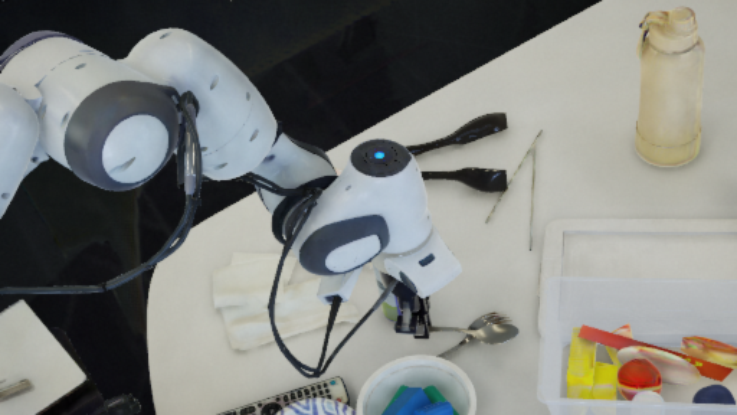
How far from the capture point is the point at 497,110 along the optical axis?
2040 millimetres

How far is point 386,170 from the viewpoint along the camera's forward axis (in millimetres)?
1419

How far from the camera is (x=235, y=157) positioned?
1.267m

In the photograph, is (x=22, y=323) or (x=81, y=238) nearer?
(x=22, y=323)

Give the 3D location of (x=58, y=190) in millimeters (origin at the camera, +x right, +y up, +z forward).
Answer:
(-803, 43, 3176)

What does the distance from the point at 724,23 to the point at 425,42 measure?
135.9cm

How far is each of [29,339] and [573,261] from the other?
766 mm

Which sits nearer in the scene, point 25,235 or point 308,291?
point 308,291

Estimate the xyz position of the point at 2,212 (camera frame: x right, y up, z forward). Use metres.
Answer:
(-0.336, -0.005, 1.124)

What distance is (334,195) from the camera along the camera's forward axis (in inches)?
56.49

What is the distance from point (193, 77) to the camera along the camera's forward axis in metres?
1.195

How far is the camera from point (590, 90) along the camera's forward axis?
2041 mm

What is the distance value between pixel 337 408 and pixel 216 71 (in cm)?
58.0

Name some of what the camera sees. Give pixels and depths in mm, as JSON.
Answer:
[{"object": "cream water bottle", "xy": [670, 141], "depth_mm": 1858}, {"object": "spoon", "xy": [495, 333], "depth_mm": 1677}]

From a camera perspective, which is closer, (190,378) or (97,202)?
(190,378)

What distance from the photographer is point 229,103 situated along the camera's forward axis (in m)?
1.230

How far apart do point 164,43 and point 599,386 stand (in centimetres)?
74.8

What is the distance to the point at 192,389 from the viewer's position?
1.727 meters
